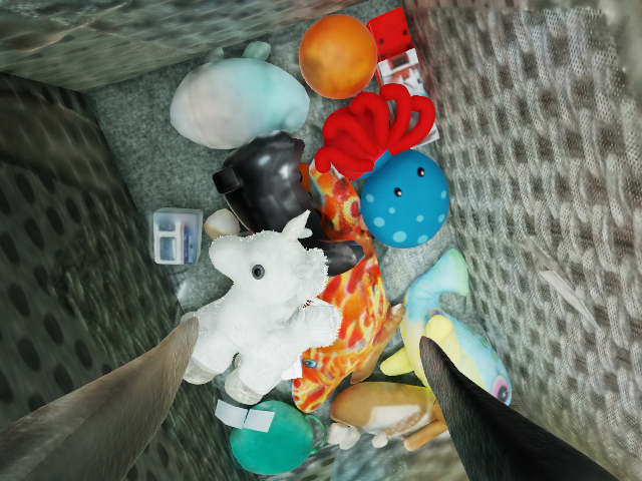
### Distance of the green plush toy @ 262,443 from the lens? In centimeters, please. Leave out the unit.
45.2

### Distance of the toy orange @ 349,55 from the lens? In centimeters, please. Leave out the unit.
36.6

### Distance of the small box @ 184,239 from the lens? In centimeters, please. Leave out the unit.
40.8

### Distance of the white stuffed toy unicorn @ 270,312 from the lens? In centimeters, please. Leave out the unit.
38.4

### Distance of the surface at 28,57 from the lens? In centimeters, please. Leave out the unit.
29.0

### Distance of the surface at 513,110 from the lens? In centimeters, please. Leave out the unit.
31.6

